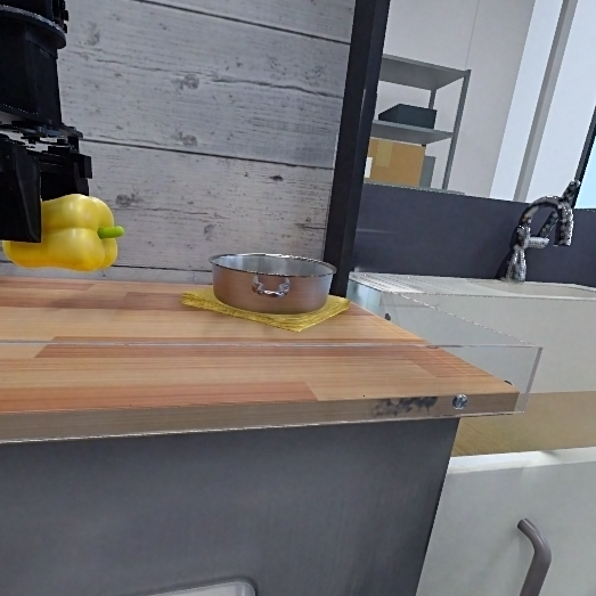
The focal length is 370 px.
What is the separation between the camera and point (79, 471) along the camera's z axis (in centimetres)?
14.7

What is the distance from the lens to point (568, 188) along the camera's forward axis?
456 mm

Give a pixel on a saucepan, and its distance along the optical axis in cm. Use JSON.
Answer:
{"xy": [290, 277], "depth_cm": 24.9}

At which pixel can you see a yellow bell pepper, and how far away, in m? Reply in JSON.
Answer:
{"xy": [78, 231], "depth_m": 0.206}

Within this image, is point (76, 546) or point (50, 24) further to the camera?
point (50, 24)

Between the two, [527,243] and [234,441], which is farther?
[527,243]

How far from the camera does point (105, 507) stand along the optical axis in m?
0.15

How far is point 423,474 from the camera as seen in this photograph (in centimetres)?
20.6

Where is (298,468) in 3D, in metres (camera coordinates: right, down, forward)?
(-0.001, 0.086, 0.180)

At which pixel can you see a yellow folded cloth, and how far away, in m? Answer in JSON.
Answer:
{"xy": [204, 301], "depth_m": 0.280}

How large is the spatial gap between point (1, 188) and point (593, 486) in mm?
432

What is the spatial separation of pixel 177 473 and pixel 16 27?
0.23 m

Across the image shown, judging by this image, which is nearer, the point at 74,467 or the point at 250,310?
the point at 74,467

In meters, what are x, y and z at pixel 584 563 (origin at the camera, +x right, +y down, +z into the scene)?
(0.231, 0.218, 0.306)

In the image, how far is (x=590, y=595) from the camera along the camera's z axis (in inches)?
12.62

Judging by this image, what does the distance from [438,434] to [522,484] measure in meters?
0.12

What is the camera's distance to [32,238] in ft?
0.65

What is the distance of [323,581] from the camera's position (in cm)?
20.2

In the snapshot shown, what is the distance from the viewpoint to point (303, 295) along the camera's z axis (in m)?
0.26

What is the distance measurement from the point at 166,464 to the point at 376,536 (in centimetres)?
12.9
